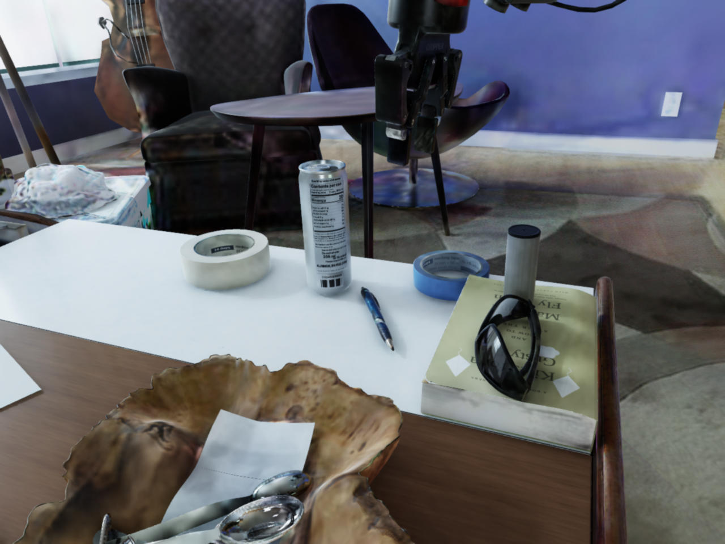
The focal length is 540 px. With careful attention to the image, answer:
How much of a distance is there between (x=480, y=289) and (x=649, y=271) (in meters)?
1.222

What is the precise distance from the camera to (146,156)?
174.3 cm

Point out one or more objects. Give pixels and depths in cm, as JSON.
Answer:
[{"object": "cream tape roll", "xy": [238, 256], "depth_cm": 68.7}, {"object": "silver can", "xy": [322, 179], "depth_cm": 59.9}]

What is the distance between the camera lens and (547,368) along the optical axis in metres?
0.461

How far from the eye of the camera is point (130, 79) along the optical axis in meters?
1.732

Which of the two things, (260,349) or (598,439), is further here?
(260,349)

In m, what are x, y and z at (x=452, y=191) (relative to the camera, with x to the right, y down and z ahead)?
(0.382, -0.341, 2.292)

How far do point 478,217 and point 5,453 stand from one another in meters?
1.785

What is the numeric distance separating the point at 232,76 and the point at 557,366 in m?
2.011

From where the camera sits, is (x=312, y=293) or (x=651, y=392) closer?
(x=312, y=293)

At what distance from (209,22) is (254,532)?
85.10 inches

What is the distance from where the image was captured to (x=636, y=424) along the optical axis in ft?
3.334

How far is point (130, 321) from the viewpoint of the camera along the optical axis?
0.624 metres

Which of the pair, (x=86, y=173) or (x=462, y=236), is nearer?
(x=86, y=173)

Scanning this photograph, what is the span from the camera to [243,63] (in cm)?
213.8

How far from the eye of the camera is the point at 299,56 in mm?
2158

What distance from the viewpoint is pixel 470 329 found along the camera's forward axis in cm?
51.9

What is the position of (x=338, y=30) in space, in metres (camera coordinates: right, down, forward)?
(-0.096, -0.988, 2.211)
